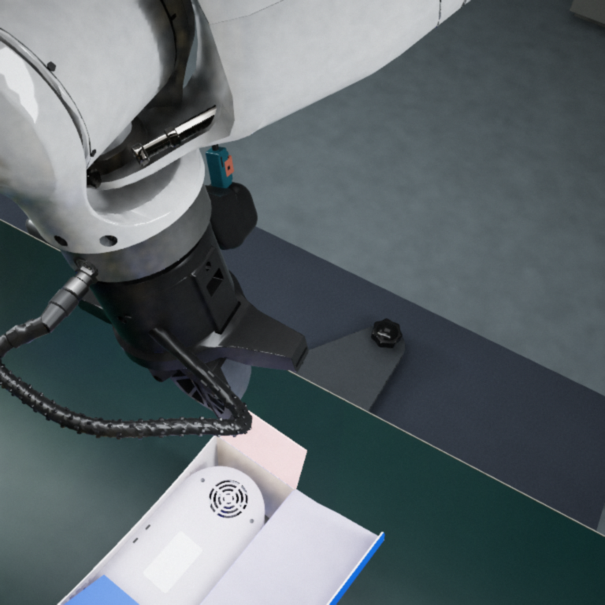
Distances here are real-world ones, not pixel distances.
The Euclidean distance from the spot at column 439, row 506 to the spot at column 308, row 94 measures 45 centimetres.
Along the depth axis, the spot at column 372, row 345 lies beyond the spot at column 308, row 94 by 127 centimetres.
Along the camera's viewing axis, the spot at column 119, row 577 is 49 centimetres out.
